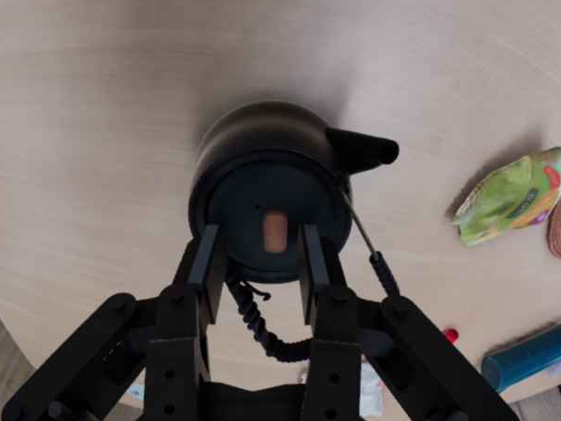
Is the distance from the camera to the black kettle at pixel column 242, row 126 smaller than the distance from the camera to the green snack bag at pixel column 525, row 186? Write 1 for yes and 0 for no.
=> 1
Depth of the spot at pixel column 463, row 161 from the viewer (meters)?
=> 0.195 m.
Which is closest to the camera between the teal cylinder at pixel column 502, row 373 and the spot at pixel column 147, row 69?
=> The spot at pixel column 147, row 69.
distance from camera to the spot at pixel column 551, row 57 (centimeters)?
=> 14.6 cm.
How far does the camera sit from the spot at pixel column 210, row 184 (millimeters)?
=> 131 mm.
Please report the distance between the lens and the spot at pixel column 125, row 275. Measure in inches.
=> 9.9 in.
